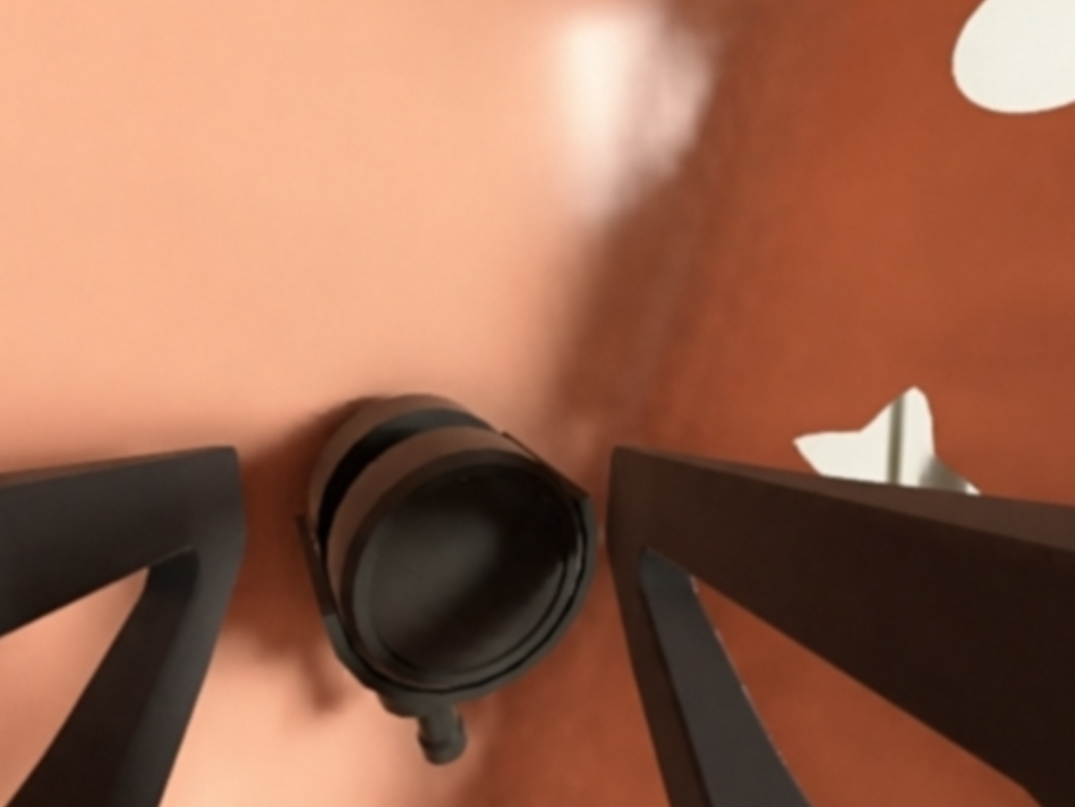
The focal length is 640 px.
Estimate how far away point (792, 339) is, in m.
0.11
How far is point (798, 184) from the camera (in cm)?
11.5
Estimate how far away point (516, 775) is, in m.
0.14
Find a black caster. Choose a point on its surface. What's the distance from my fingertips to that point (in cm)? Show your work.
Where the fingertips would meet: at (425, 494), depth: about 8.4 cm
Black caster: at (433, 503), depth: about 7.8 cm
Ahead = object depth - fingertip depth = 7.8 - 8.4 = -0.6 cm
Right of the fingertips: about 0.1 cm
Down from the fingertips: about 0.0 cm
Total distance = sqrt(ahead^2 + right^2 + down^2) = sqrt((-0.6)^2 + 0.1^2 + 0.0^2) = 0.6 cm
